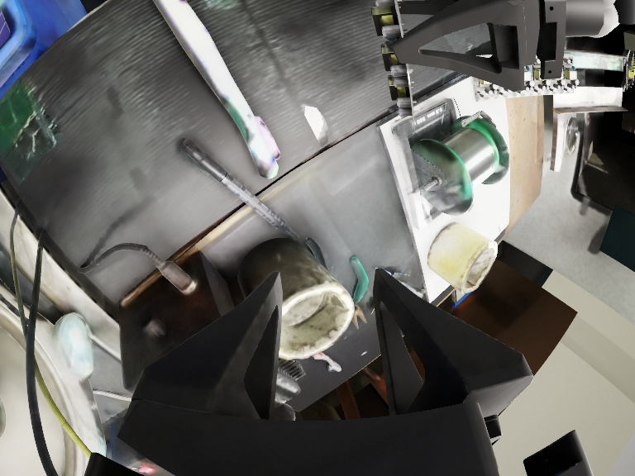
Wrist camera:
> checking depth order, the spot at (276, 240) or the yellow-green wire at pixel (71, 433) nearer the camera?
yellow-green wire at pixel (71, 433)
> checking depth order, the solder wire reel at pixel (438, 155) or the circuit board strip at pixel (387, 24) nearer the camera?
circuit board strip
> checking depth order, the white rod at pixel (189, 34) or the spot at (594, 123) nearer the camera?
white rod at pixel (189, 34)
